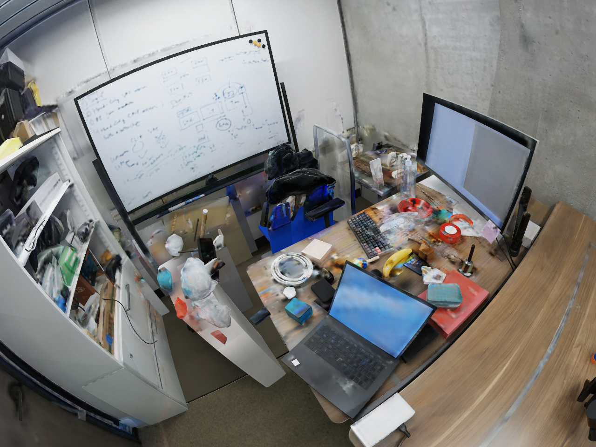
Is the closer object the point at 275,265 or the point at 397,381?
the point at 397,381

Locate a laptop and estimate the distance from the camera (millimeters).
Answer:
(354, 364), 702 millimeters

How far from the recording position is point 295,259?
1.119m

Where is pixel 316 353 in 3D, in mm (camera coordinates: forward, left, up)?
(755, -57, -396)

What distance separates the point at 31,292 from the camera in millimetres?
600

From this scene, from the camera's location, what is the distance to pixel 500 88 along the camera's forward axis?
1.022 metres

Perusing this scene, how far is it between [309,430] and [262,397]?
346mm

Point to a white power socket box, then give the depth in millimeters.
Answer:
(374,430), 463 millimeters

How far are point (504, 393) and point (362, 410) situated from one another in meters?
0.395

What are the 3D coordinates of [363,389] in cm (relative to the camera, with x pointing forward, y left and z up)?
(63.5, -18.3, -46.1)

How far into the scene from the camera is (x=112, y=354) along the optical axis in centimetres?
94.4

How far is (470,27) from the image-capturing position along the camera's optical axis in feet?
3.151

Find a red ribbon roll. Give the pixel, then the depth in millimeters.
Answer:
(453,233), 998 millimeters

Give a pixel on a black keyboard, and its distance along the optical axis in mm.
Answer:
(366,243), 1093 mm

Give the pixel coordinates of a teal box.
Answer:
(442,292)

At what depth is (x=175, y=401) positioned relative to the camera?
123.6 centimetres

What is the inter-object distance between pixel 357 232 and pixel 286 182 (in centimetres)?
47.8

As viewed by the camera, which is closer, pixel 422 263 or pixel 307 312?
pixel 307 312

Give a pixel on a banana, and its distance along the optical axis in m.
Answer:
(396, 258), 0.974 m

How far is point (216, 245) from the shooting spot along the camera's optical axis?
57.74 inches

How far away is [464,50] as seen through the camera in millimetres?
1081

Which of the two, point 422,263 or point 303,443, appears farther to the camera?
point 303,443

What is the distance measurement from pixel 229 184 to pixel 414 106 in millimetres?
1370
